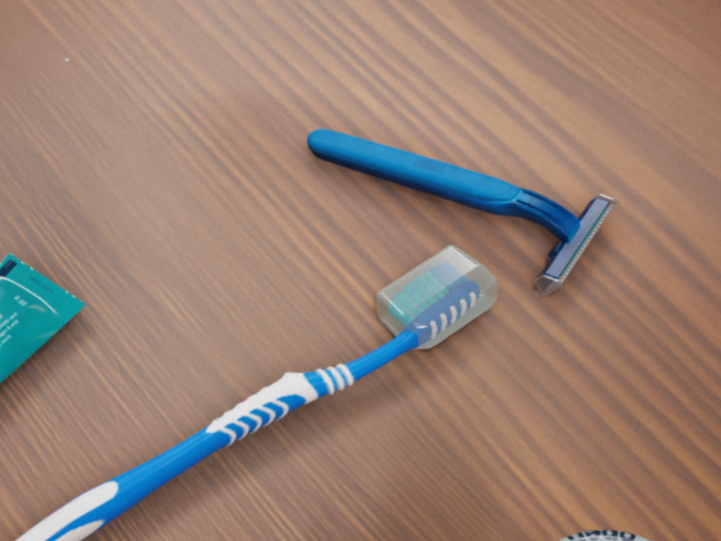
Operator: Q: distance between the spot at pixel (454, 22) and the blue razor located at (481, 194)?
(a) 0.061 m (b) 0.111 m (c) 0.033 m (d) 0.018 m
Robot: b
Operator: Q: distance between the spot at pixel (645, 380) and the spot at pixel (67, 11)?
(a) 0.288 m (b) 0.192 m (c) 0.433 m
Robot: a
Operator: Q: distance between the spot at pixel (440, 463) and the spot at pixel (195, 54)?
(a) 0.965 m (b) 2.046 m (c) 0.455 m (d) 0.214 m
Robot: d
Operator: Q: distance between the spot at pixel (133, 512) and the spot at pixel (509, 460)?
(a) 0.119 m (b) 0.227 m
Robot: a
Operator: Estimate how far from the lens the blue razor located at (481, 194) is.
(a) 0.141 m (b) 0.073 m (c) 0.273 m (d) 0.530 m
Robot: d
